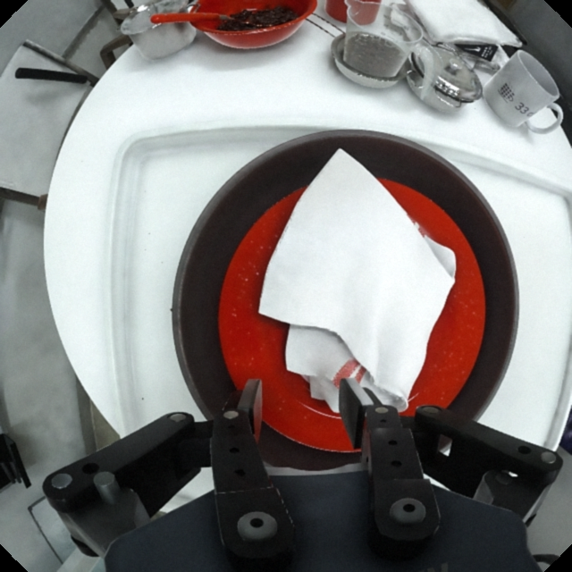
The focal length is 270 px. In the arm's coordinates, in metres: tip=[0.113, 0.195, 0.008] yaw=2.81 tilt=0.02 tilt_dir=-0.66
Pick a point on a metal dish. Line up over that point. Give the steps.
Metal dish: at (367, 81)
Spot straight below the gripper: (297, 352)
Offset right in the image ≈ 0.086 m
Offset up in the image ≈ 0.294 m
Image right, in the arm's axes = (cos(yaw), sin(yaw)) = (cos(2.81), sin(2.81)) = (-0.946, 0.326)
Image up, in the arm's axes = (-sin(yaw), cos(yaw)) = (-0.326, -0.946)
Move = offset right × image right + offset up × image up = 0.086 × (-0.946, 0.326) + 0.294 × (-0.326, -0.946) = (-0.177, -0.250) m
Goal = tip + move = (0.113, 0.195) + (-0.177, -0.250) = (-0.064, -0.055) m
Distance to move = √((-0.177)² + (-0.250)²) = 0.306 m
Lined up to begin with (within 0.02 m)? 0.306 ≥ 0.02, so no
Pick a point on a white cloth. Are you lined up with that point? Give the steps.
White cloth: at (364, 329)
Spot straight below the gripper: (297, 352)
Offset right in the image ≈ 0.050 m
Offset up in the image ≈ 0.024 m
Image right, in the arm's axes = (cos(yaw), sin(yaw)) = (cos(2.81), sin(2.81)) = (-0.946, 0.326)
Image up, in the arm's axes = (-sin(yaw), cos(yaw)) = (-0.326, -0.946)
Move = offset right × image right + offset up × image up = 0.050 × (-0.946, 0.326) + 0.024 × (-0.326, -0.946) = (-0.055, -0.006) m
Goal = tip + move = (0.113, 0.195) + (-0.055, -0.006) = (0.058, 0.189) m
Distance to move = √((-0.055)² + (-0.006)²) = 0.055 m
Lined up (within 0.02 m)? 0.055 ≥ 0.02, so no
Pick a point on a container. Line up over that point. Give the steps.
Container: at (151, 42)
Spot straight below the gripper: (297, 352)
Offset right in the image ≈ -0.186 m
Offset up in the image ≈ 0.377 m
Image right, in the arm's axes = (cos(yaw), sin(yaw)) = (cos(2.81), sin(2.81)) = (-0.946, 0.326)
Image up, in the arm's axes = (-sin(yaw), cos(yaw)) = (-0.326, -0.946)
Move = offset right × image right + offset up × image up = -0.186 × (-0.946, 0.326) + 0.377 × (-0.326, -0.946) = (0.053, -0.417) m
Goal = tip + move = (0.113, 0.195) + (0.053, -0.417) = (0.166, -0.222) m
Distance to move = √(0.053² + (-0.417)²) = 0.420 m
Lined up to begin with (within 0.02 m)? 0.420 ≥ 0.02, so no
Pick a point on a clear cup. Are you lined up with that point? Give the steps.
Clear cup: at (379, 37)
Spot straight below the gripper: (297, 352)
Offset right in the image ≈ 0.080 m
Offset up in the image ≈ 0.292 m
Image right, in the arm's axes = (cos(yaw), sin(yaw)) = (cos(2.81), sin(2.81)) = (-0.946, 0.326)
Image up, in the arm's axes = (-sin(yaw), cos(yaw)) = (-0.326, -0.946)
Move = offset right × image right + offset up × image up = 0.080 × (-0.946, 0.326) + 0.292 × (-0.326, -0.946) = (-0.171, -0.250) m
Goal = tip + move = (0.113, 0.195) + (-0.171, -0.250) = (-0.058, -0.055) m
Distance to move = √((-0.171)² + (-0.250)²) = 0.303 m
Lined up (within 0.02 m)? 0.303 ≥ 0.02, so no
